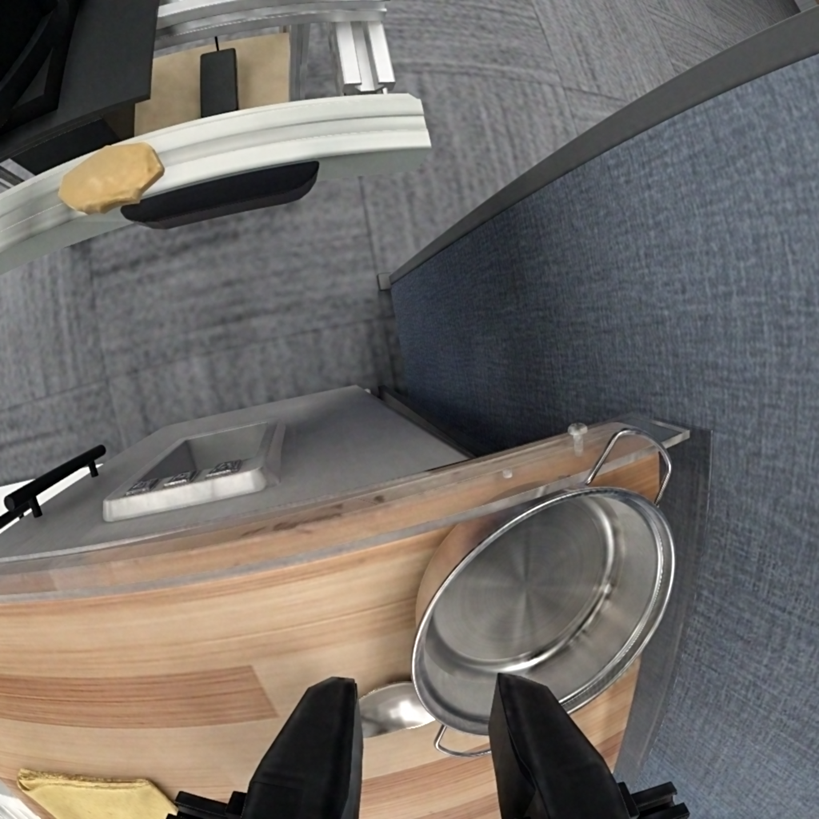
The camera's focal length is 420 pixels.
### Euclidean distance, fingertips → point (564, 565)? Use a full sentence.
The gap between the jaw tips and point (564, 565) is about 0.080 m.

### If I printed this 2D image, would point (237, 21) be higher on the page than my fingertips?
Yes.

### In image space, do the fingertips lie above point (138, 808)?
Yes.

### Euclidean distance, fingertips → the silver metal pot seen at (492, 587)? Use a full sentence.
The gap between the jaw tips and the silver metal pot seen at (492, 587) is about 0.057 m.

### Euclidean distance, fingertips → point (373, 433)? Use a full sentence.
The gap between the jaw tips and point (373, 433) is about 0.244 m.

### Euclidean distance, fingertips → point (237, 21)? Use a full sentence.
The gap between the jaw tips and point (237, 21) is about 0.230 m.

